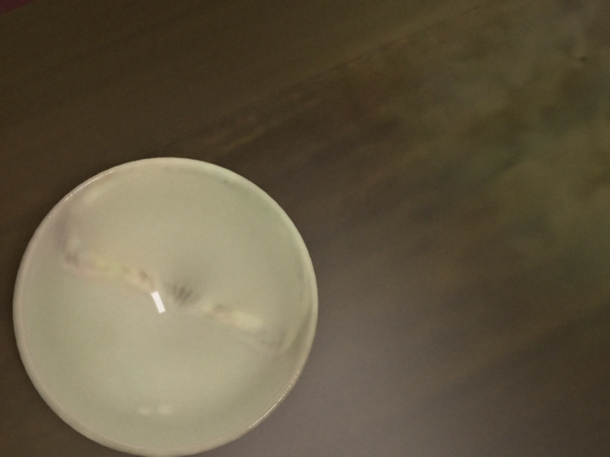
1. Which has the larger distance to the camera, the pale green bowl near (160,324) or the spot at pixel (190,447)?
the pale green bowl near (160,324)
2. Tell me how far it is between the spot at pixel (240,186) and the pale green bowl near (160,324).
7.1 centimetres
3. How far does the spot at pixel (128,403) sit from the spot at pixel (149,217)?
7.3 centimetres
4. What's the camera depth reading for the spot at pixel (143,337)?
36.5 centimetres
5. quick q: the spot at pixel (149,217) under 50 centimetres from the cam? True or false?
true
6. Work out how far the spot at pixel (240,186) is from the camera's viewpoint.
33.8 centimetres
